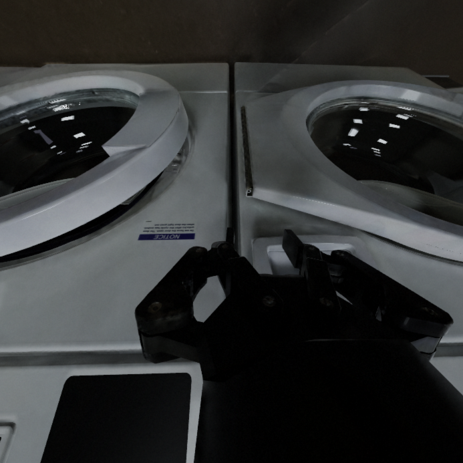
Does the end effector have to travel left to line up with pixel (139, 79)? Yes
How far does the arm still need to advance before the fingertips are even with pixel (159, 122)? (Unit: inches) 4.5 inches
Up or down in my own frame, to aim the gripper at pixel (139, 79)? Up
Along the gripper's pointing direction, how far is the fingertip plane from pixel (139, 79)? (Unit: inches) 10.8 inches
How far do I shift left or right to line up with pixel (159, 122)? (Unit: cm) 13.5 centimetres to the left
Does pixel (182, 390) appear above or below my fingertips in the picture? Below
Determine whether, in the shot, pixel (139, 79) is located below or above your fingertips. Above
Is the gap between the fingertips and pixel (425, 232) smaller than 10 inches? Yes
